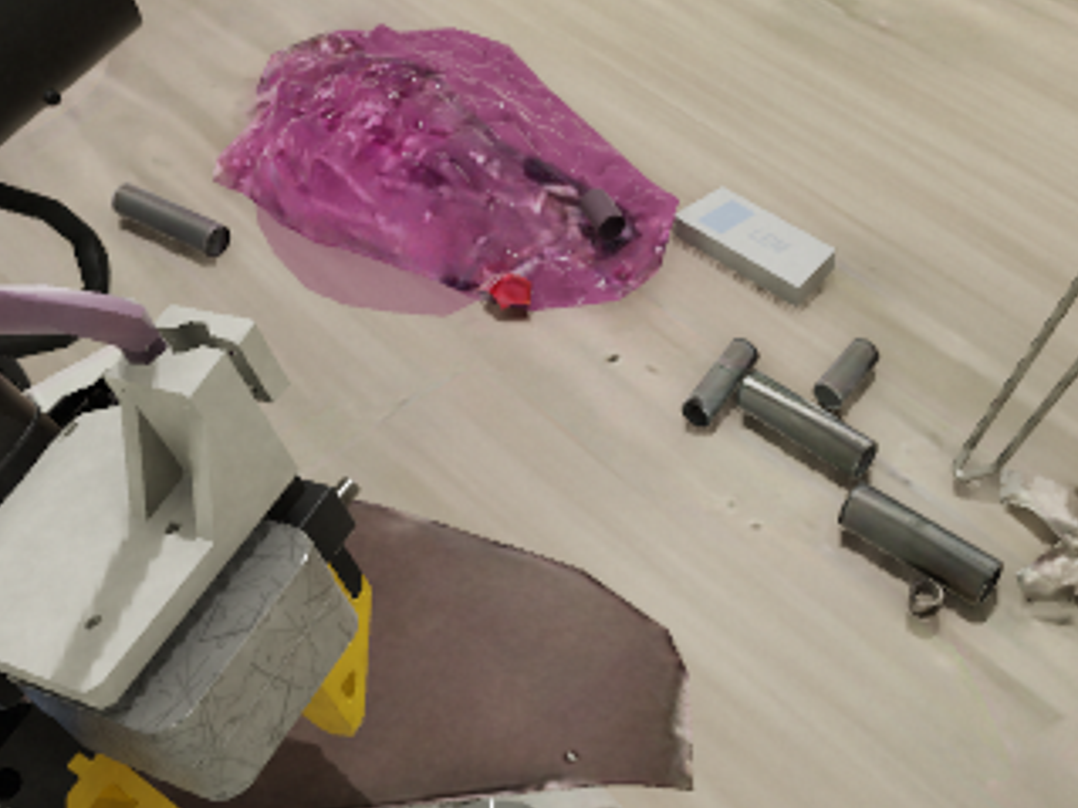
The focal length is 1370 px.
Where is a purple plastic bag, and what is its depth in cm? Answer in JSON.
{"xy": [366, 191], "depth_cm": 92.7}
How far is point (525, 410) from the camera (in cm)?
85.5
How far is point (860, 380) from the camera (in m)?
0.849
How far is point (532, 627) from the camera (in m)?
0.411
